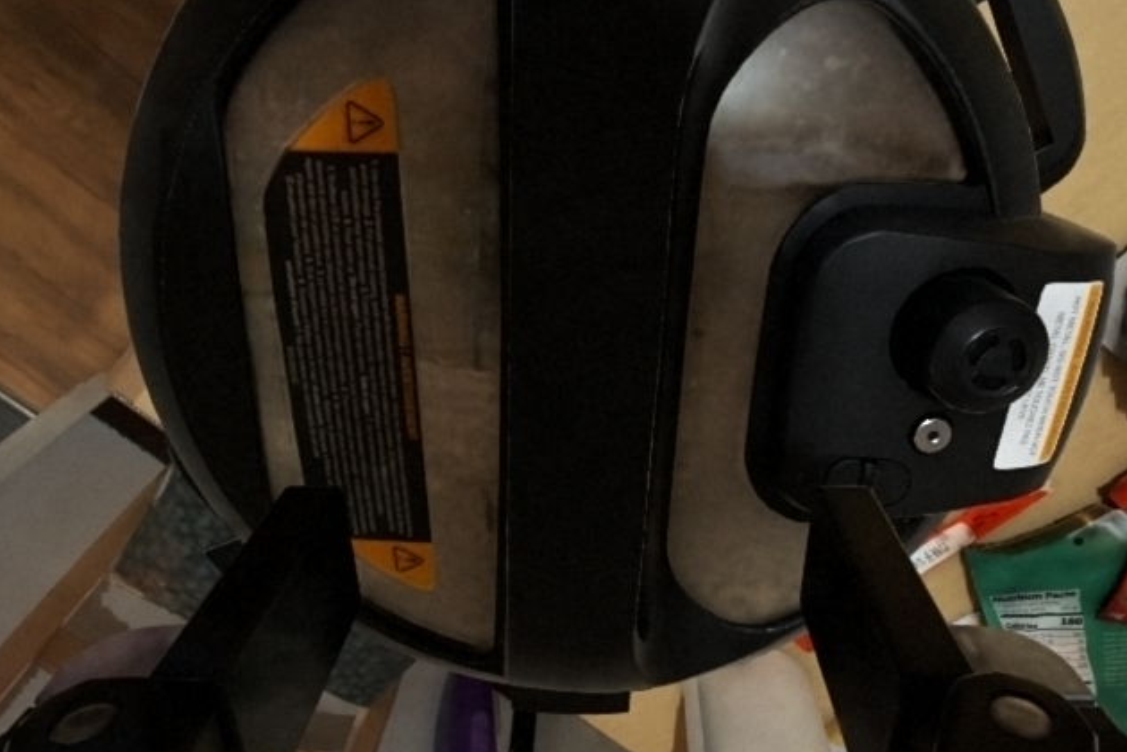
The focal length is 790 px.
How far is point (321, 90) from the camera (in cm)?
18.4
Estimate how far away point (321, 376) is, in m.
0.208
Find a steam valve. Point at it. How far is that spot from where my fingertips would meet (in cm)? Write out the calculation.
Where the fingertips would meet: at (582, 524), depth: about 11.8 cm
Steam valve: at (963, 328), depth: about 17.5 cm
Forward = object depth - fingertip depth = 17.5 - 11.8 = 5.7 cm
Right of the fingertips: about 8.2 cm
Down from the fingertips: about -3.4 cm
Total distance = sqrt(forward^2 + right^2 + down^2) = sqrt(5.7^2 + 8.2^2 + (-3.4)^2) = 10.5 cm
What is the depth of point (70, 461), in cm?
123.0
